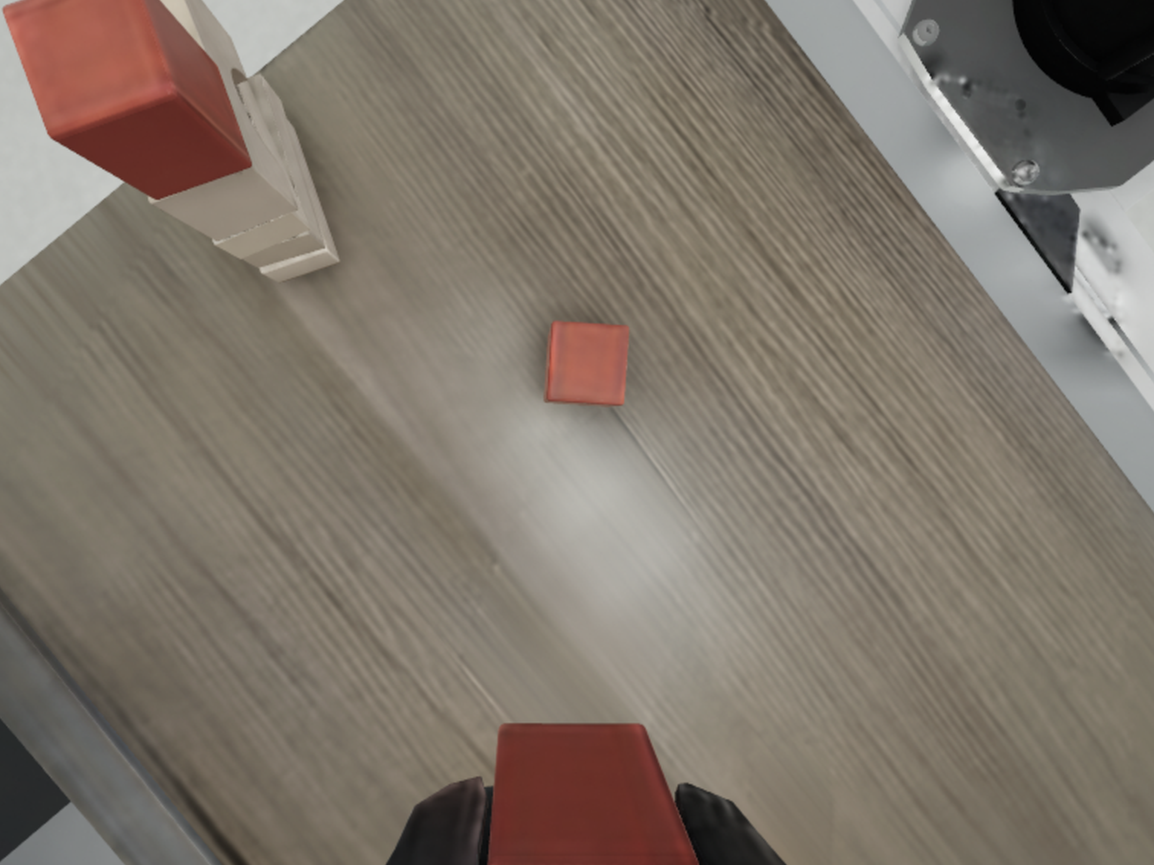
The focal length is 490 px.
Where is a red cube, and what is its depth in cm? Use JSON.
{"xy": [113, 72], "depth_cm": 10.2}
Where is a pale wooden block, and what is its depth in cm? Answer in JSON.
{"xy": [306, 263], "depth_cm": 19.9}
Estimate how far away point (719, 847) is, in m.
0.070
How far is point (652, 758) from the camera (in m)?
0.087
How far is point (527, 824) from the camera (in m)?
0.073
